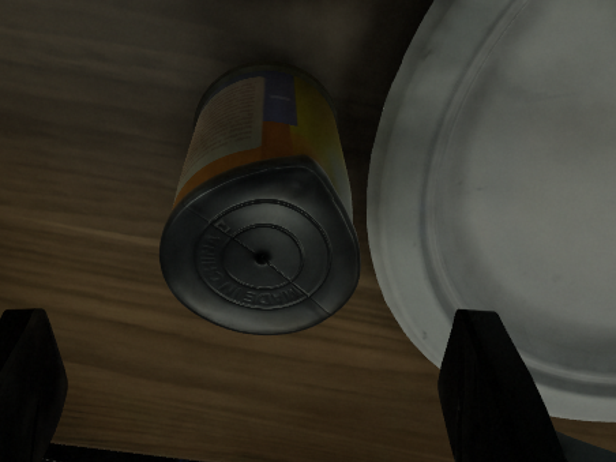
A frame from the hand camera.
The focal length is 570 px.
how wide the food can near (281, 225) is? 4.1cm or so.
Distance of the food can near (281, 225) from the lens? 12.0cm from the camera.
